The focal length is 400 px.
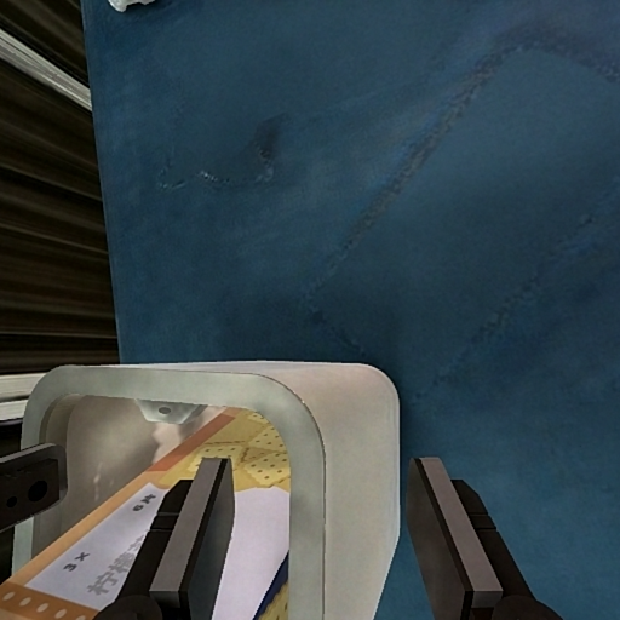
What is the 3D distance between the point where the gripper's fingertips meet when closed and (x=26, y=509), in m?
0.10

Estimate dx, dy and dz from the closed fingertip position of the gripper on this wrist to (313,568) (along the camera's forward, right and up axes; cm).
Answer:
(1.6, -0.2, -2.9)

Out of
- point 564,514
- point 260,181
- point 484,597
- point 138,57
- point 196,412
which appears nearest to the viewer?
point 484,597

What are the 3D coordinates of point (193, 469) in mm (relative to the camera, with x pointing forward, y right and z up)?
(195, -57, -77)

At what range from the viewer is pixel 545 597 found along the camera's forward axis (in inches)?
9.24

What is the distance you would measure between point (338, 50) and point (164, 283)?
24.2 cm

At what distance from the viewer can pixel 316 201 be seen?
1.024 feet

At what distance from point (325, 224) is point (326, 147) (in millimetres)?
62

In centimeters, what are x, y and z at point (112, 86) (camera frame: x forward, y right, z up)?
(41.1, -20.2, 22.8)

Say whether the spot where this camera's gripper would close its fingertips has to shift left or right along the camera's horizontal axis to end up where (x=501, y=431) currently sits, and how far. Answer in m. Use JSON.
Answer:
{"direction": "right", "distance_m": 0.117}

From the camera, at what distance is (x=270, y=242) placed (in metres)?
0.33

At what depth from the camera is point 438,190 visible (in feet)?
0.91

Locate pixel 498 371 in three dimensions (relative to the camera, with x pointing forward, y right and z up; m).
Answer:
(0.254, 0.119, -0.039)

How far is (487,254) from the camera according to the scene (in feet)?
0.86

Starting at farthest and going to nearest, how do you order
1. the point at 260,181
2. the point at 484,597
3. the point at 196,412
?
the point at 260,181
the point at 196,412
the point at 484,597

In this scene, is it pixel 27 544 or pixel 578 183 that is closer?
pixel 27 544

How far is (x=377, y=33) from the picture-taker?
0.999 ft

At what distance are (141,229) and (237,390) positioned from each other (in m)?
0.30

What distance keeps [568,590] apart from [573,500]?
0.165 ft

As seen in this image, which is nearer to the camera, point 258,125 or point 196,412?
point 196,412

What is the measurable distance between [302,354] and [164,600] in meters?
0.24

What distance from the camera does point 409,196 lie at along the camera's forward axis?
0.28 meters

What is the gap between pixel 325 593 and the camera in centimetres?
12.1

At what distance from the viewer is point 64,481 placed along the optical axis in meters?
0.15

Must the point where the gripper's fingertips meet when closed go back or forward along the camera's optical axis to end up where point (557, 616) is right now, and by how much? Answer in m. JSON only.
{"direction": "back", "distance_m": 0.039}

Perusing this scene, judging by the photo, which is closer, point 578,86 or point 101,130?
point 578,86

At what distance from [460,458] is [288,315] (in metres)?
0.15
